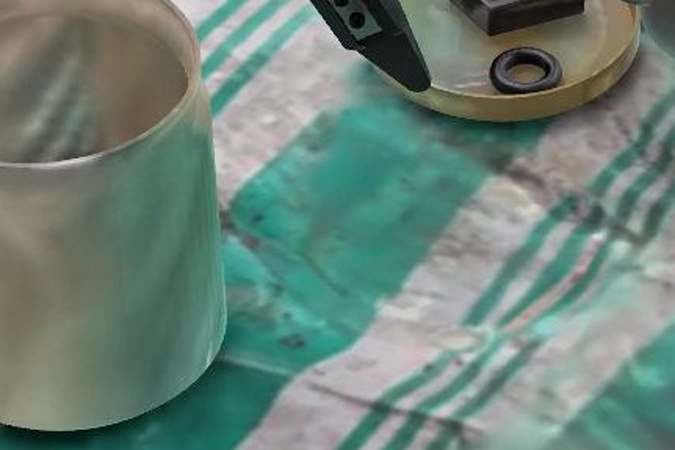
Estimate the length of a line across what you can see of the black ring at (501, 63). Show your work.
Physical span ≈ 2.8 cm
Edges: (488, 74), (560, 66)
Apparent span = √((560 − 488)² + (74 − 66)²) = 72 px
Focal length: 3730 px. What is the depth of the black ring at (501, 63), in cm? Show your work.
Distance = focal length × physical span / apparent span = 3730 × 2.8 / 72 = 145.1 cm
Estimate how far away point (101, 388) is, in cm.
131.1
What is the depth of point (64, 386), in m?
1.308
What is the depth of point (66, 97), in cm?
135.5
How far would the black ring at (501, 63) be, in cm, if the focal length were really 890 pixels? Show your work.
Distance = focal length × physical span / apparent span = 890 × 2.8 / 72 = 34.6 cm
